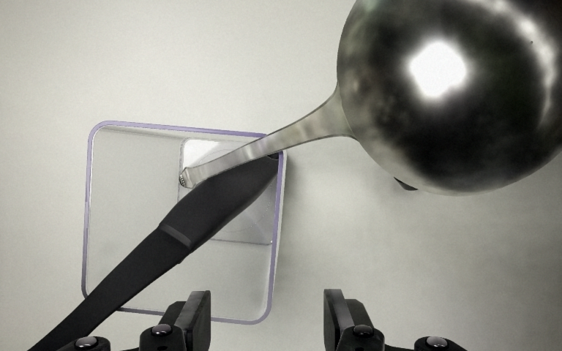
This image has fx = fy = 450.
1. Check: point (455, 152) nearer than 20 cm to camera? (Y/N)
Y
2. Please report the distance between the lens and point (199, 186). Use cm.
31.6
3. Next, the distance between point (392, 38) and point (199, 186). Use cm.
20.8
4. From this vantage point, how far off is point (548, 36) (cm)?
12.5
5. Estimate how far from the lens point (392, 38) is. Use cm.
13.5
